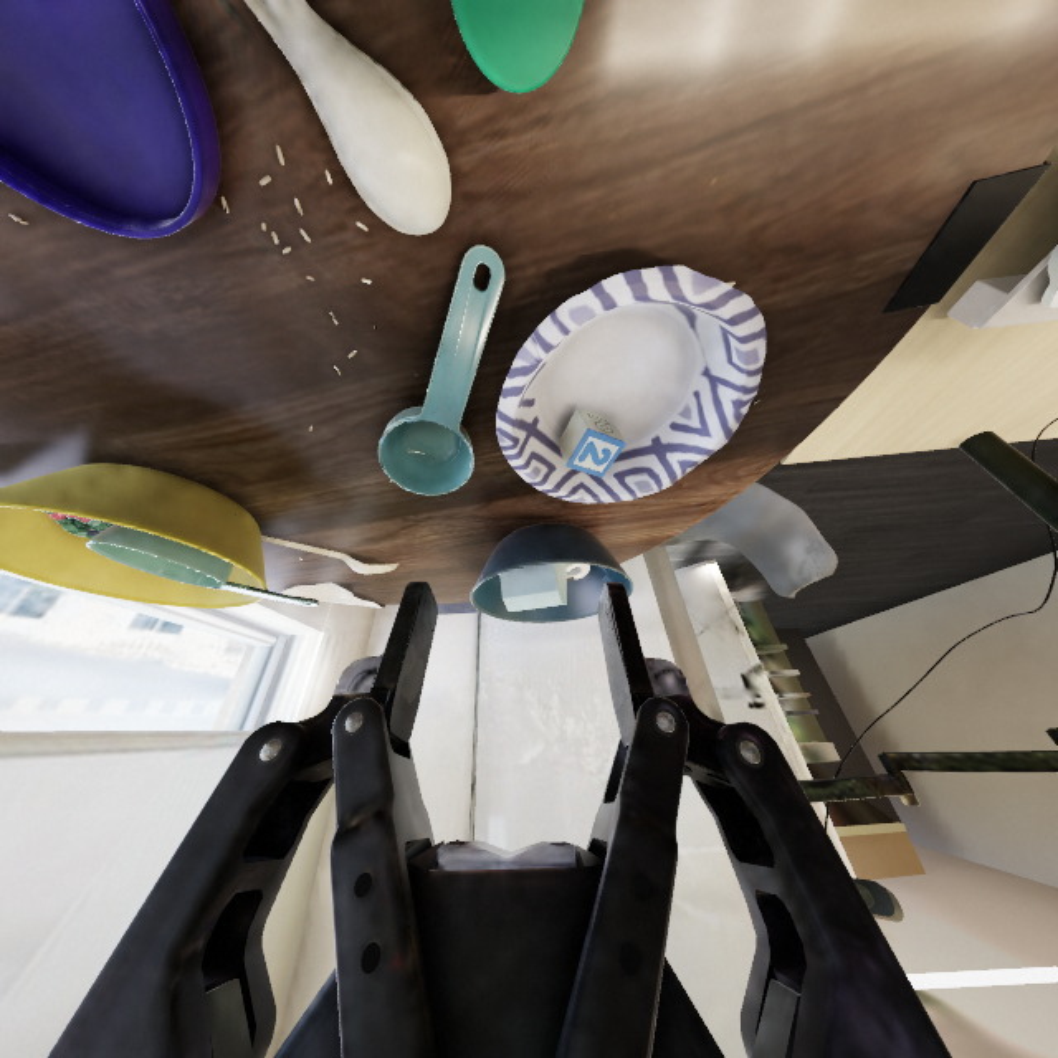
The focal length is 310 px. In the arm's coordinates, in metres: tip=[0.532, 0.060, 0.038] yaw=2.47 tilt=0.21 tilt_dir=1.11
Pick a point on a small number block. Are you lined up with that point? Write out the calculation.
Small number block: at (597, 453)
Where the gripper would land: (512, 422)
Error right in the picture ≈ 0.055 m
Error up in the picture ≈ -0.027 m
Picture right, in the arm's axes = (cos(yaw), sin(yaw)) = (cos(2.47), sin(2.47)) = (-0.783, 0.622)
Picture up, in the arm's axes = (-sin(yaw), cos(yaw)) = (-0.622, -0.783)
Move = error right × picture right + error up × picture up = 0.055 × (-0.783, 0.622) + (-0.027) × (-0.622, -0.783) = (-0.026, 0.055) m
New position = tip + move = (0.532, 0.060) + (-0.026, 0.055) = (0.506, 0.115) m
Distance to move = √((-0.026)² + 0.055²) = 0.061 m
Lined up (within 0.02 m)? 0.061 ≥ 0.02, so no
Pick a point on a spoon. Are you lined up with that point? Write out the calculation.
Spoon: at (417, 202)
Where the gripper would land: (512, 422)
Error right in the picture ≈ -0.034 m
Error up in the picture ≈ 0.086 m
Picture right, in the arm's axes = (cos(yaw), sin(yaw)) = (cos(2.47), sin(2.47)) = (-0.783, 0.622)
Picture up, in the arm's axes = (-sin(yaw), cos(yaw)) = (-0.622, -0.783)
Move = error right × picture right + error up × picture up = -0.034 × (-0.783, 0.622) + 0.086 × (-0.622, -0.783) = (-0.027, -0.088) m
New position = tip + move = (0.532, 0.060) + (-0.027, -0.088) = (0.505, -0.028) m
Distance to move = √((-0.027)² + (-0.088)²) = 0.092 m
Lined up (within 0.02 m)? 0.092 ≥ 0.02, so no
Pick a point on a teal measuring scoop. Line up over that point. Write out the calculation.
Teal measuring scoop: at (445, 453)
Where the gripper would land: (512, 422)
Error right in the picture ≈ -0.054 m
Error up in the picture ≈ -0.049 m
Picture right, in the arm's axes = (cos(yaw), sin(yaw)) = (cos(2.47), sin(2.47)) = (-0.783, 0.622)
Picture up, in the arm's axes = (-sin(yaw), cos(yaw)) = (-0.622, -0.783)
Move = error right × picture right + error up × picture up = -0.054 × (-0.783, 0.622) + (-0.049) × (-0.622, -0.783) = (0.073, 0.005) m
New position = tip + move = (0.532, 0.060) + (0.073, 0.005) = (0.605, 0.065) m
Distance to move = √(0.073² + 0.005²) = 0.073 m
Already lined up (within 0.02 m)? 0.073 ≥ 0.02, so no
